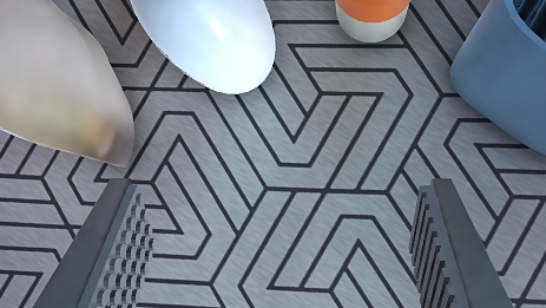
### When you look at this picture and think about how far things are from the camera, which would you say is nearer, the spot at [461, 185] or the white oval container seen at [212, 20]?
white oval container seen at [212, 20]

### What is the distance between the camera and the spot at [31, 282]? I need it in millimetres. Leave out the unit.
275

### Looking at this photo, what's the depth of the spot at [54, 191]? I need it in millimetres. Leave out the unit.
278

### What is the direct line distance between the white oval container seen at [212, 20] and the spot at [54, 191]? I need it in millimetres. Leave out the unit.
143

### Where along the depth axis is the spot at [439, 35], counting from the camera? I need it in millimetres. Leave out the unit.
253

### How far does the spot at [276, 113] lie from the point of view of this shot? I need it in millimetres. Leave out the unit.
263

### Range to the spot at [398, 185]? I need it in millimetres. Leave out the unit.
249

